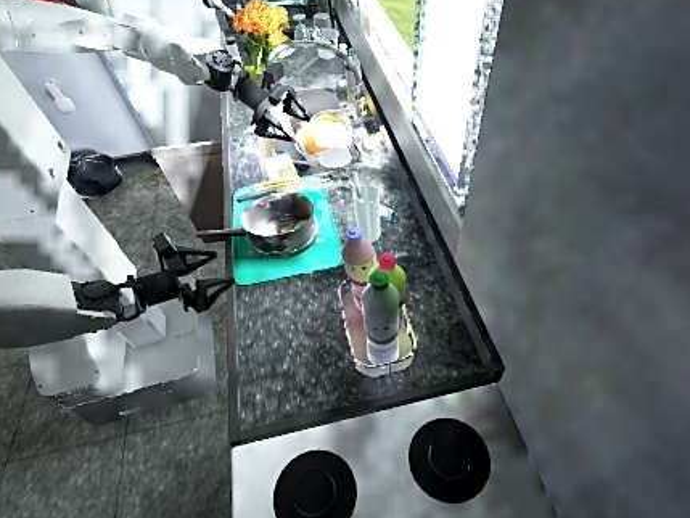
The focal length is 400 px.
Estimate the distance from the camera to the orange flowers at (253, 36).
a) 1653 mm
b) 2879 mm
Answer: a)
In this picture, how far from the camera is the pan at (269, 217)?
a) 1178 mm
b) 1751 mm
c) 792 mm
d) 2603 mm
Answer: a)
Pixel (439, 435) vs pixel (611, 370), which is nearer the lens?
a) pixel (439, 435)
b) pixel (611, 370)
Answer: b)
Of pixel (26, 275) and pixel (68, 398), which lies nearer to the camera?
a) pixel (68, 398)
b) pixel (26, 275)
Answer: b)
Is pixel (380, 12) or is pixel (555, 139) the farther one from the camera?
a) pixel (555, 139)
b) pixel (380, 12)
Answer: b)
Could you estimate how far pixel (156, 393) is from the camera?
a) 1522 mm
b) 5323 mm
c) 2847 mm
Answer: a)
Distance of the pan at (269, 217) relative to pixel (68, 398)?
a) 978 mm
b) 1526 mm
Answer: a)
